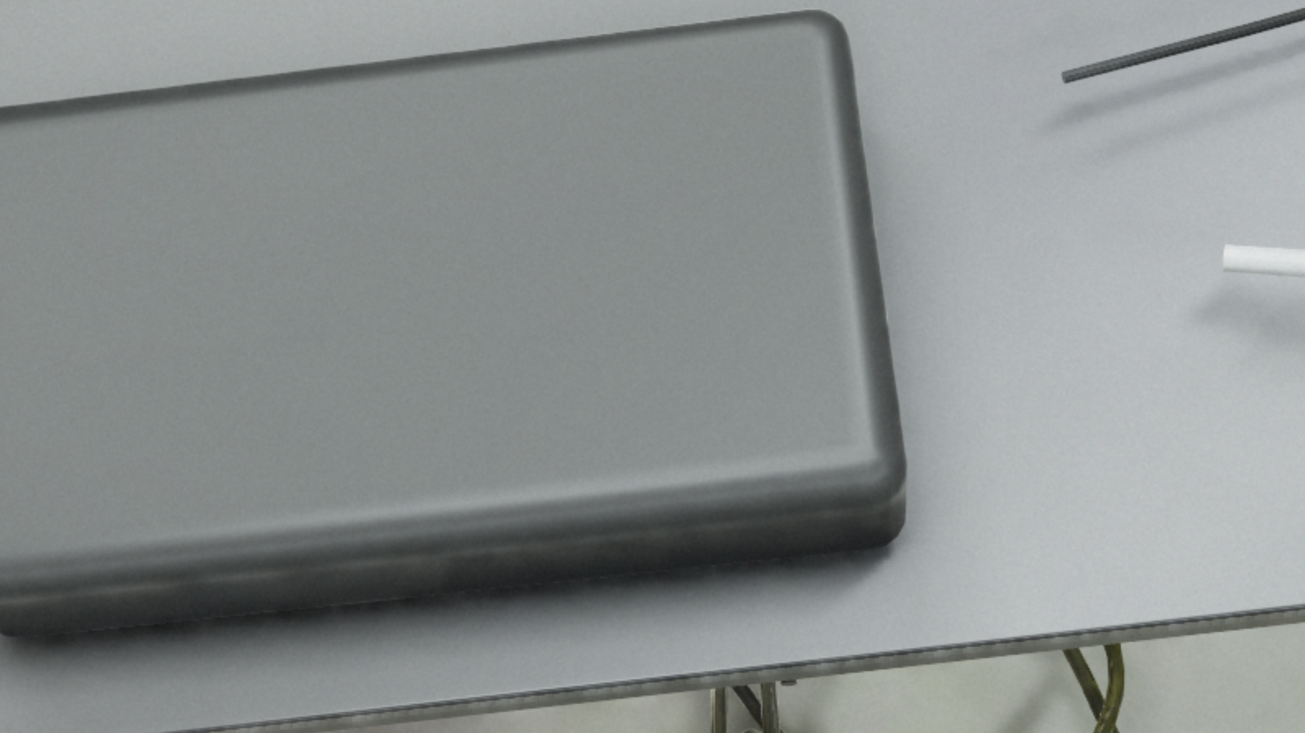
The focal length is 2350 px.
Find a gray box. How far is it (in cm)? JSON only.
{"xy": [437, 298], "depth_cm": 48.2}
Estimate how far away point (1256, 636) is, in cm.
131.0
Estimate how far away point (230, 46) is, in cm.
56.7
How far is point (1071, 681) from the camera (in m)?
1.311
